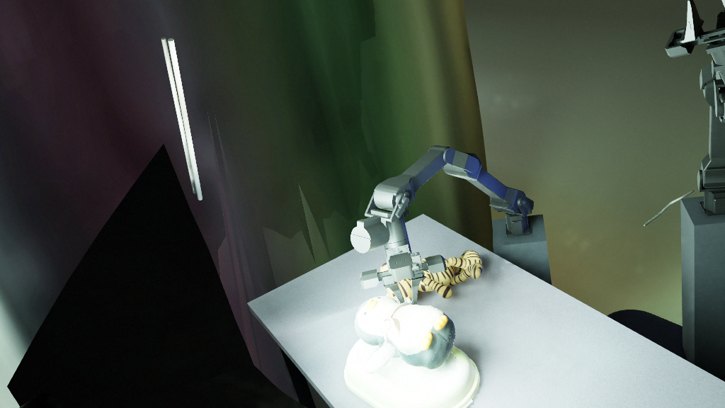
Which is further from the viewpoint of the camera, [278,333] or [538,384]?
[278,333]

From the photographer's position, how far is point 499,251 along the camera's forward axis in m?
1.83

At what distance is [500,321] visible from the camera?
154.8 cm

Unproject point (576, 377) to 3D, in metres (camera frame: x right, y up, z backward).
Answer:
(0.424, -0.344, -1.348)

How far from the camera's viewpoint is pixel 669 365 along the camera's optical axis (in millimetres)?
1321

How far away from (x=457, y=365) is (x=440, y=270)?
0.654 ft

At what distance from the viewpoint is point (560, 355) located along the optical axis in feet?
4.63

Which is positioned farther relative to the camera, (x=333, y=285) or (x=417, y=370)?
(x=333, y=285)

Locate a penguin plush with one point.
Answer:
(394,338)

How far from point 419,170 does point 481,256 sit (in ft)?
1.39

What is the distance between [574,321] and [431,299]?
35.0 centimetres

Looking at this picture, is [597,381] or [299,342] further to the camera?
[299,342]

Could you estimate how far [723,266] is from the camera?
1748 millimetres

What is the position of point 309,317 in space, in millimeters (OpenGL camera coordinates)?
(-136, -289, -1730)

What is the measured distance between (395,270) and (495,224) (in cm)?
61.6

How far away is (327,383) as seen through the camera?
4.916ft

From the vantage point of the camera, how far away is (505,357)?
4.739 feet

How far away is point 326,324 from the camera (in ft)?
5.54
